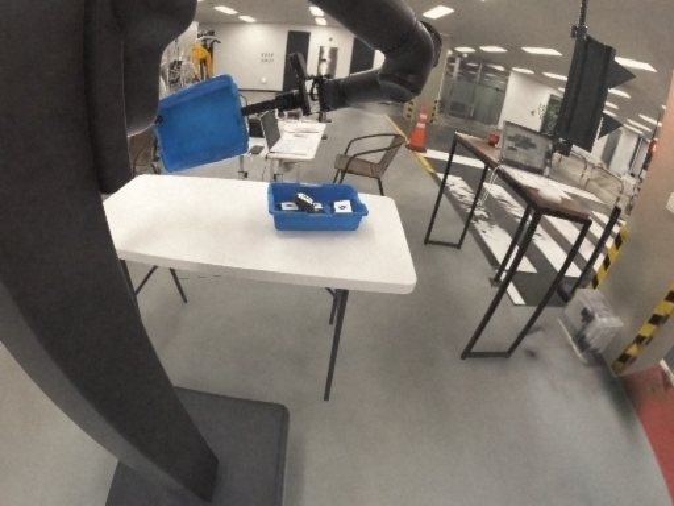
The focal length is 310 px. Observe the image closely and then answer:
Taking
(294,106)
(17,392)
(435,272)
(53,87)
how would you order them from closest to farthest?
1. (53,87)
2. (294,106)
3. (17,392)
4. (435,272)

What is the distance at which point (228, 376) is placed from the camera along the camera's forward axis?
1316 millimetres

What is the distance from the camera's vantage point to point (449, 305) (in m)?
1.924

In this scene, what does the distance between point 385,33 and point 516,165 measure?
1289mm

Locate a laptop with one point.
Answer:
(533, 145)

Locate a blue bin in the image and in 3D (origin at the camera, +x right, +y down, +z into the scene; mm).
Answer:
(346, 222), at (32, -99, 985)

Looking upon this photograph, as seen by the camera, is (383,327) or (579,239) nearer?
(579,239)

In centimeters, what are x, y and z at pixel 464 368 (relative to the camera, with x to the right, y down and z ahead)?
(69.0, 62.6, 150.6)

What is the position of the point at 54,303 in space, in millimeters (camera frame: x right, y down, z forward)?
(-272, 49, 207)

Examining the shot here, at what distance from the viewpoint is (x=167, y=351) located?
135.6cm

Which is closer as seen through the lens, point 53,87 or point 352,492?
point 53,87

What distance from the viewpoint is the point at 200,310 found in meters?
1.621

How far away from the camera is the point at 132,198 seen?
104.4cm

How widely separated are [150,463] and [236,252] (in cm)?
59.3

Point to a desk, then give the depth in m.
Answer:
[544, 206], 1.027 m

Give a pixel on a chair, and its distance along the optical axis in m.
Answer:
[352, 166], 2.596 m

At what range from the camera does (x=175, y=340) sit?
4.657ft

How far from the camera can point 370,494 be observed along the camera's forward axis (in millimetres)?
941

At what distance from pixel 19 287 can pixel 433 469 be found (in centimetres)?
141.5

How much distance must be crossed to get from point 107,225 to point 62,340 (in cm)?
14.4

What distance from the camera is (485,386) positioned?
1.408 meters
